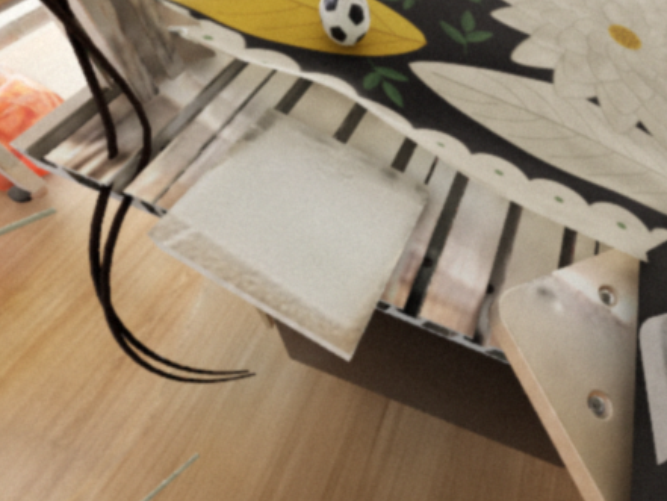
* **the toy soccer ball located at <348, 15> distance to camera:** 243 mm
* **far object pixel <593, 488> vs pixel <285, 188>:** pixel <285, 188>
* **nearest to cam (pixel <460, 308>|pixel <58, 126>):** pixel <460, 308>
* **camera range to the white square slab located at <316, 252>:** 175 mm
* **pixel <601, 476> z distance from camera:** 116 mm
* **the toy soccer ball located at <348, 15> to the white square slab located at <316, 252> straight line:** 168 mm
